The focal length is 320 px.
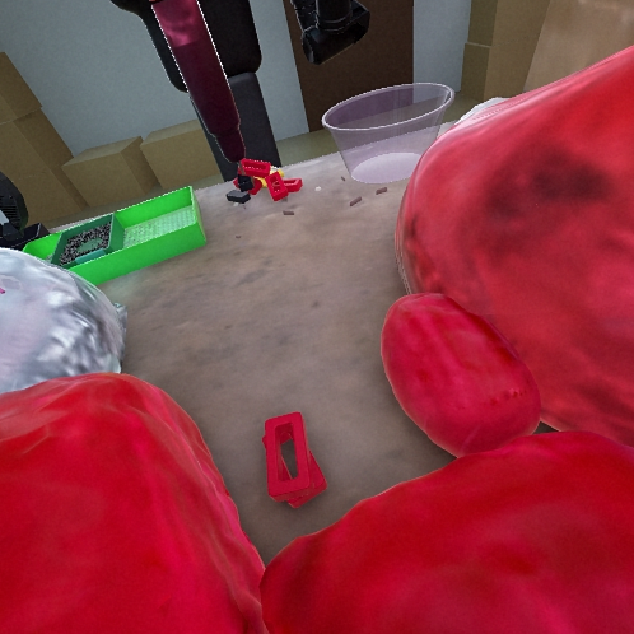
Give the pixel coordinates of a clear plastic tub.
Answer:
(363, 126)

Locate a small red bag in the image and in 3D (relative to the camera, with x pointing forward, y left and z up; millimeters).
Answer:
[465, 363], at (155, -72, -22)

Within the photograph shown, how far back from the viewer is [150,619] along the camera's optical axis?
0.091 metres

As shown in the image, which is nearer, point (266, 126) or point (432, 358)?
point (432, 358)

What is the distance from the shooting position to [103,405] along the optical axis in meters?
0.134

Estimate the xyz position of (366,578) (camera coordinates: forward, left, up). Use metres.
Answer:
(0.098, -0.015, -0.080)

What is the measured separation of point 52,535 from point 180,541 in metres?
0.037

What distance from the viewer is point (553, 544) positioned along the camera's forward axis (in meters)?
0.095

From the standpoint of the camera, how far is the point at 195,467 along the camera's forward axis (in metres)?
0.164

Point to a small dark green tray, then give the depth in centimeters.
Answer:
(59, 250), 43.8 centimeters

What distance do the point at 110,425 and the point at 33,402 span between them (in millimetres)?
38

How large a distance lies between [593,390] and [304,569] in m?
0.145

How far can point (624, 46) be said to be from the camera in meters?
0.353

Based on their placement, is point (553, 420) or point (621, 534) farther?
point (553, 420)

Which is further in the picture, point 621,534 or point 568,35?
point 568,35

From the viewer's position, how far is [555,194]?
152 mm

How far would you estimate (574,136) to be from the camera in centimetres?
15.5

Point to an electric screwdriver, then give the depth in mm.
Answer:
(200, 87), 284 mm

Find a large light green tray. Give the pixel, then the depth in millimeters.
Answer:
(149, 236), 468 millimeters

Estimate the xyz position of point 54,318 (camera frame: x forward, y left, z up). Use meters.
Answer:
(0.229, 0.187, -0.001)

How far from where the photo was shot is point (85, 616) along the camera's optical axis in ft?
0.271

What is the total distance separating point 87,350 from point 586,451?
30.0 centimetres
